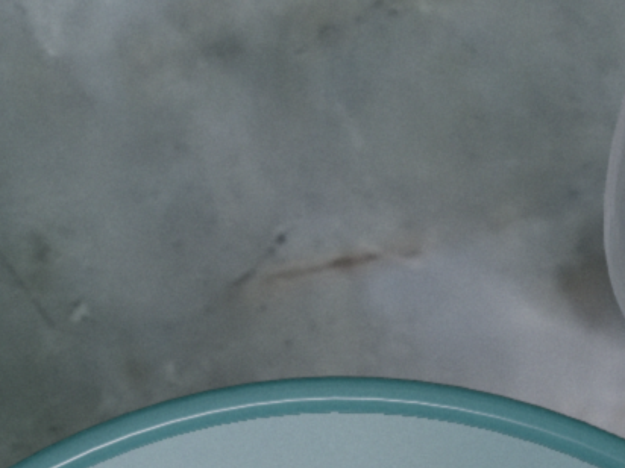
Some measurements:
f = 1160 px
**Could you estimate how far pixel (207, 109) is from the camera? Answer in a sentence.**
The depth of pixel (207, 109) is 20.2 centimetres.

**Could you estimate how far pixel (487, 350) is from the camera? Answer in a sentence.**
The depth of pixel (487, 350) is 19.0 centimetres.

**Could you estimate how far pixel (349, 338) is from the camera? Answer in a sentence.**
The depth of pixel (349, 338) is 19.0 centimetres.

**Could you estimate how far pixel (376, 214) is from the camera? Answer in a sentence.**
The depth of pixel (376, 214) is 19.7 centimetres.

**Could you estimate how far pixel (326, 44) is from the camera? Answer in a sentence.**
The depth of pixel (326, 44) is 20.7 centimetres.

